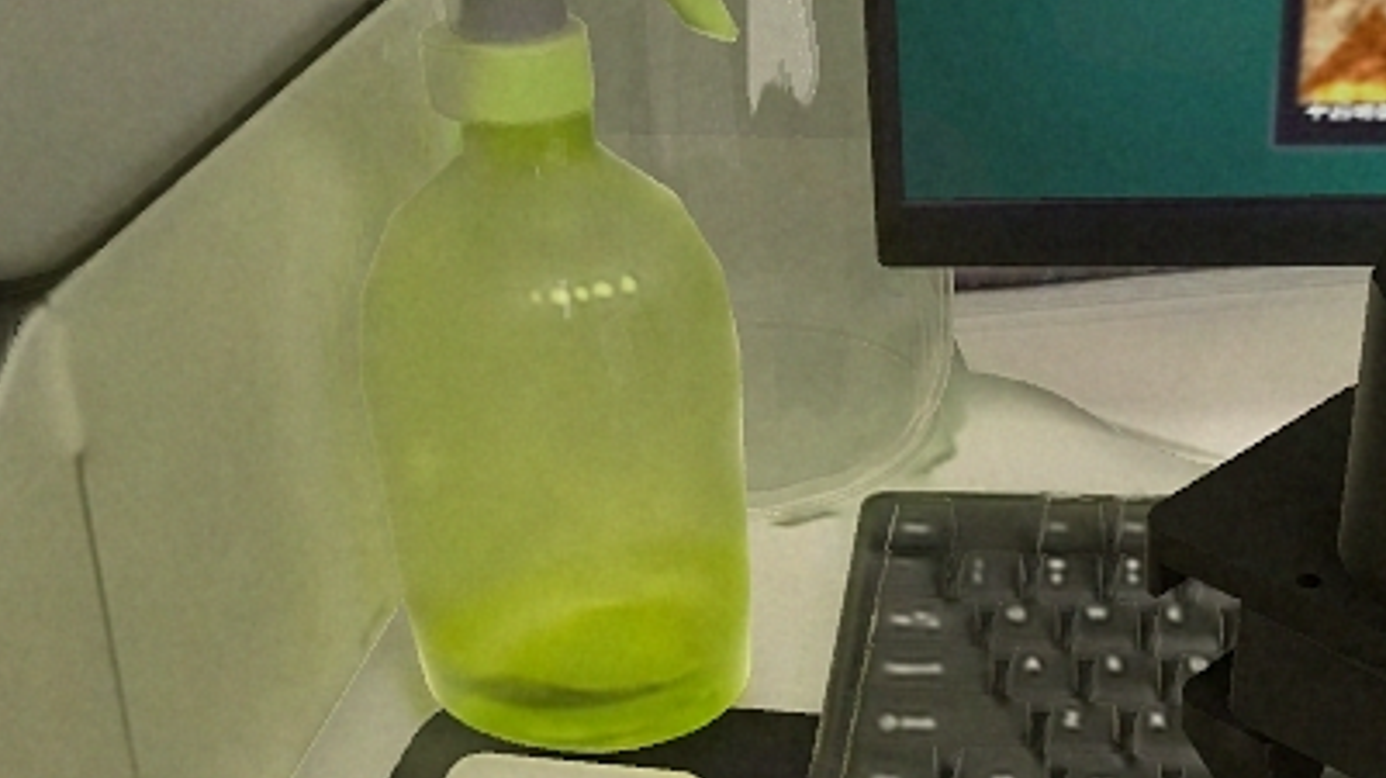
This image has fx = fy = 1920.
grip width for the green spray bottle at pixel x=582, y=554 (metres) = 0.081
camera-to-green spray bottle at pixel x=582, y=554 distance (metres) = 0.408
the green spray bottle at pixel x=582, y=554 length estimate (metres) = 0.138
